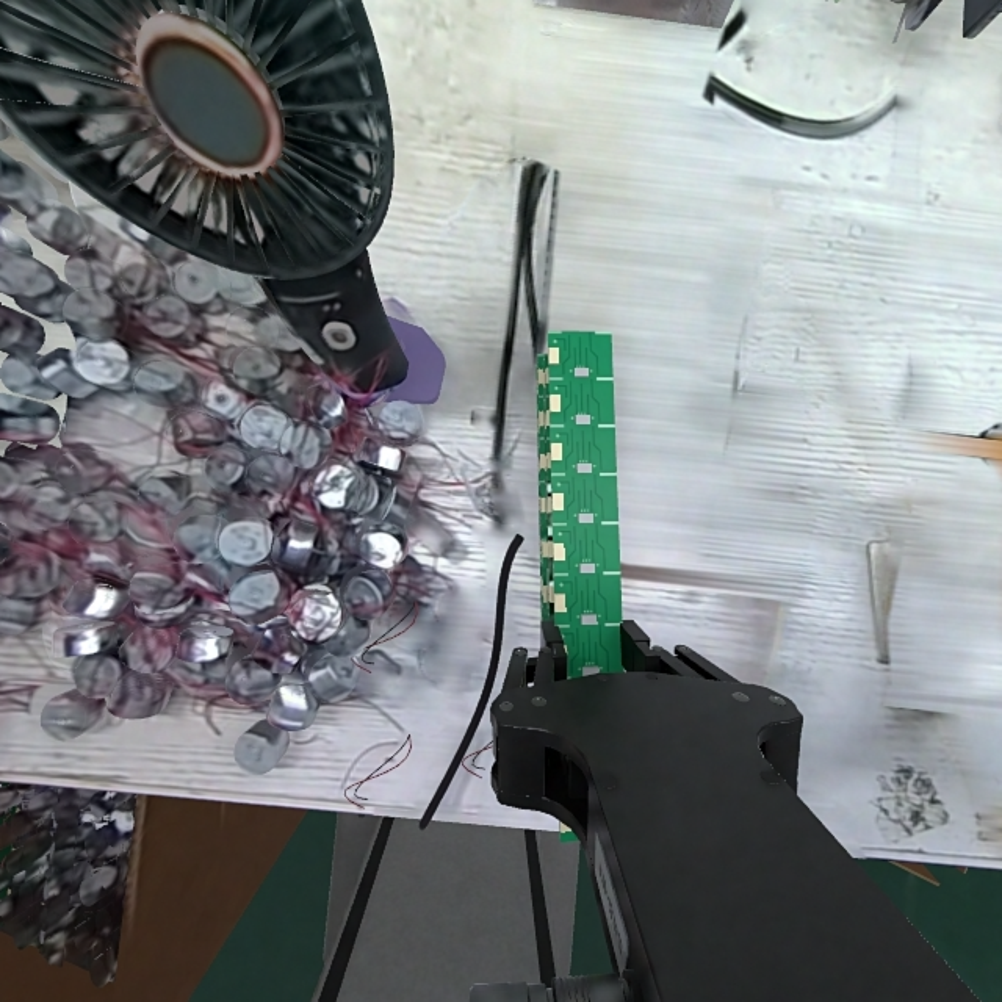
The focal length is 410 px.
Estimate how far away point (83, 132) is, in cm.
9.8
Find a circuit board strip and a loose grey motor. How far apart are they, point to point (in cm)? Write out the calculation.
Circuit board strip: pixel (597, 625), depth ≈ 18.4 cm
Loose grey motor: pixel (296, 716), depth ≈ 20.7 cm
Difference across the image ≈ 15.4 cm
Depth difference = 20.7 − 18.4 = 2.3 cm
Distance = √(difference across the image² + depth difference²) = √(15.4² + 2.3²) = 15.6 cm
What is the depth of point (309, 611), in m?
0.20
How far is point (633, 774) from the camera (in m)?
0.09
